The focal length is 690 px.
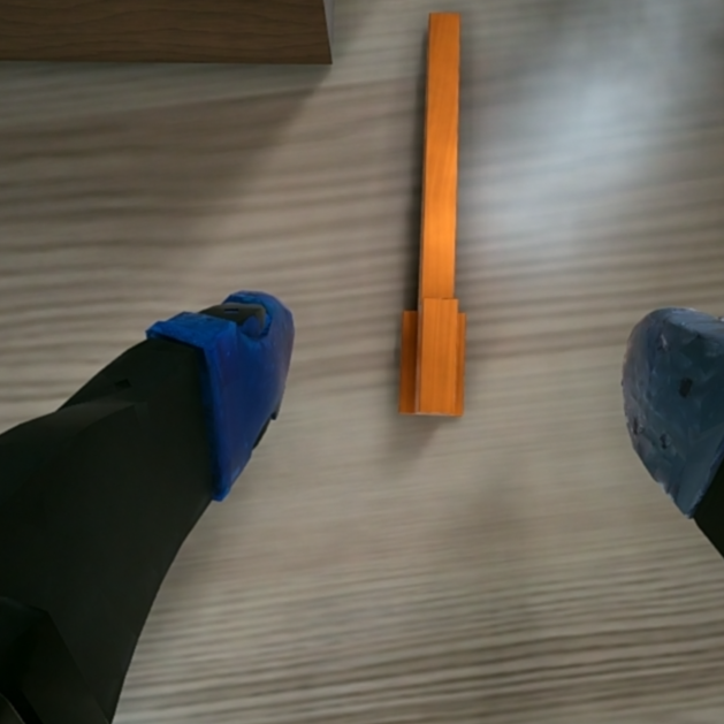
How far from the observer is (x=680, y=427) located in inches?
4.04

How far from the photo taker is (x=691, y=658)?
0.168 m

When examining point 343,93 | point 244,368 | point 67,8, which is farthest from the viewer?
point 343,93

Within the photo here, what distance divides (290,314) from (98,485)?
50 millimetres

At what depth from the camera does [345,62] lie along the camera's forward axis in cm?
18.5

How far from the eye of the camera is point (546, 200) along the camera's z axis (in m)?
0.180

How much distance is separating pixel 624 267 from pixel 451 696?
0.381ft

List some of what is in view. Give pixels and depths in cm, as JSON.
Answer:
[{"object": "orange bar", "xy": [421, 366], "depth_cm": 15.4}]

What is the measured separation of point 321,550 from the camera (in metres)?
0.173

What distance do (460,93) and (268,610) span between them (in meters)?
0.143

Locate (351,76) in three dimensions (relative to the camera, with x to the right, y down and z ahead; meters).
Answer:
(-0.003, -0.076, 0.185)

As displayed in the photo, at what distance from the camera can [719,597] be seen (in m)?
0.169

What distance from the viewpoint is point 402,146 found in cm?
18.2

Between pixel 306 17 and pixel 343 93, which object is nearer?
pixel 306 17

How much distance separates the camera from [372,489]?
0.174 meters

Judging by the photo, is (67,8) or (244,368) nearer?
(244,368)

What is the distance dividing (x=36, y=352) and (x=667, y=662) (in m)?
0.177

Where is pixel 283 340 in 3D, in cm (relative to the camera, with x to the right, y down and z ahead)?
(-1.3, -0.4, 11.3)
